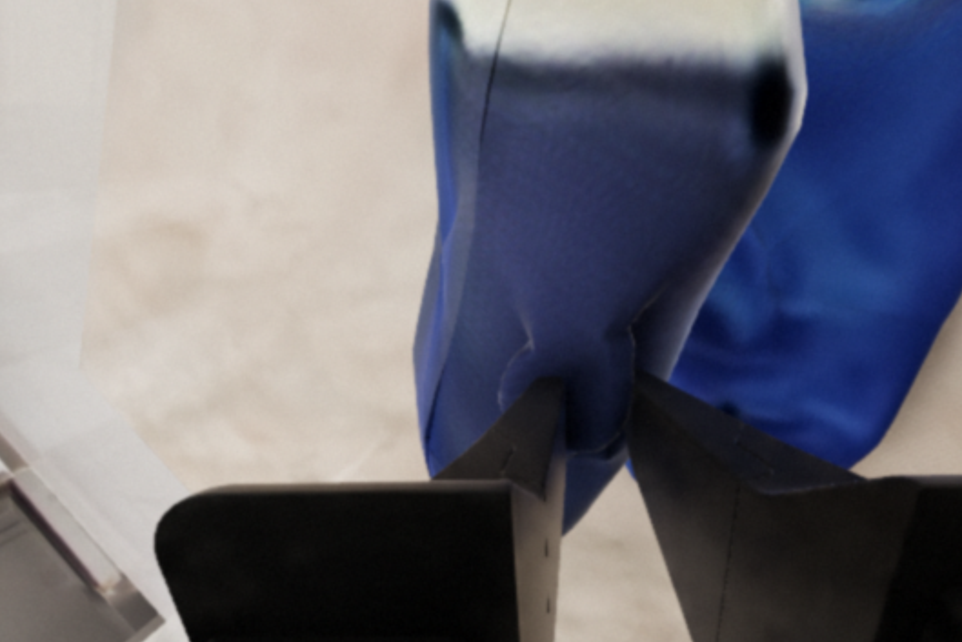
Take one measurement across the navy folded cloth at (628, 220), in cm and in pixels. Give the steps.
Real span ≈ 7.4 cm
Edges: (438, 211), (747, 226)
Apparent span = √((747 − 438)² + (226 − 211)²) = 309 px
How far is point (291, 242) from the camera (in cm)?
36.2
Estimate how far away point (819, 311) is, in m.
0.196
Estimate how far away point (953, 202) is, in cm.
16.9
